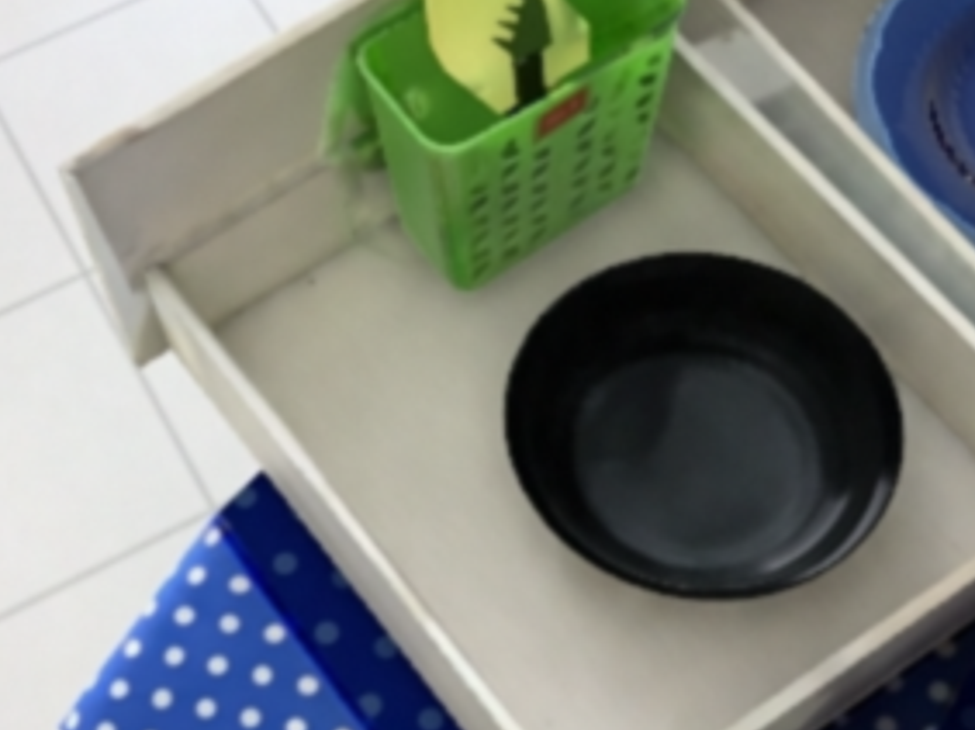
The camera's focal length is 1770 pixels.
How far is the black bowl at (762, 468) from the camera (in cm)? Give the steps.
Real size: about 20.1 cm
Edge pixels: (504, 427), (902, 427)
Size in pixels = 902 - 504 = 398 px
Distance = focal length * real size / size in pixels = 1770 * 20.1 / 398 = 89.4 cm
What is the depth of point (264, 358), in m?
1.001
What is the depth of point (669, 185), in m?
1.039
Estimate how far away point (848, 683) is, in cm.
84.1
